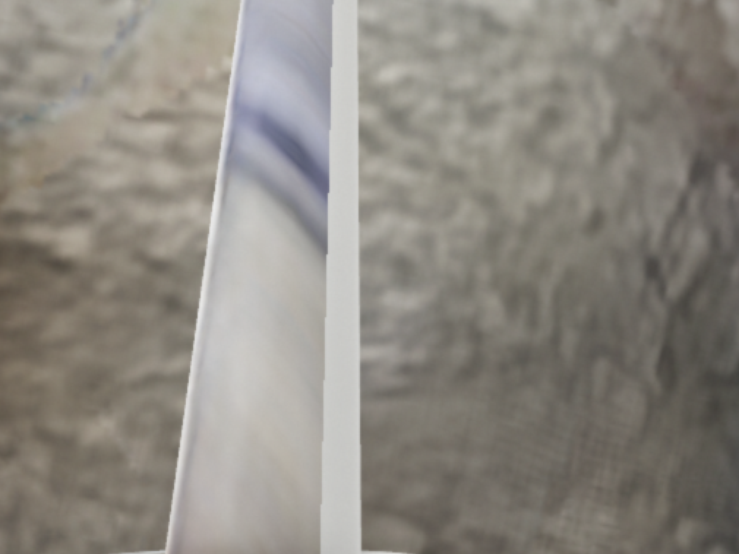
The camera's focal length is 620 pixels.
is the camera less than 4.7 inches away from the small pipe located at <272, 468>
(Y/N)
Y
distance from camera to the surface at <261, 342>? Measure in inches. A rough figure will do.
3 inches
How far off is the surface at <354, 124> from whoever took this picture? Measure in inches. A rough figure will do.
5 inches
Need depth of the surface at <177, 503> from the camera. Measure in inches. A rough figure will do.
3 inches
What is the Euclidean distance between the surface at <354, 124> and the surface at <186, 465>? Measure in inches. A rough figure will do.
3 inches
